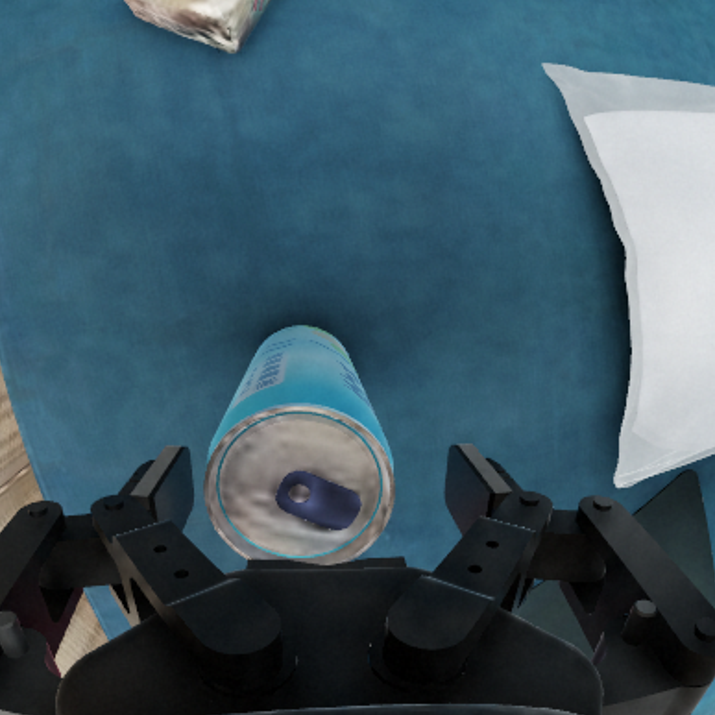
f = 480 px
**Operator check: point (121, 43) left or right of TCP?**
Left.

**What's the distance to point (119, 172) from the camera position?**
24.0 cm.

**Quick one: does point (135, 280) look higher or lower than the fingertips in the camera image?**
Higher.

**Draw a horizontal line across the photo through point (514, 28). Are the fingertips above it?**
No.

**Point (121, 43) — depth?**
22.1 cm.

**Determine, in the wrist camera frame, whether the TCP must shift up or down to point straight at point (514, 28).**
Up.

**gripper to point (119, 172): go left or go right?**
Left.

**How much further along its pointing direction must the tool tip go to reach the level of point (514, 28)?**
12.1 cm.

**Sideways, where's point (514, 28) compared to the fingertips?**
12.3 cm to the right.

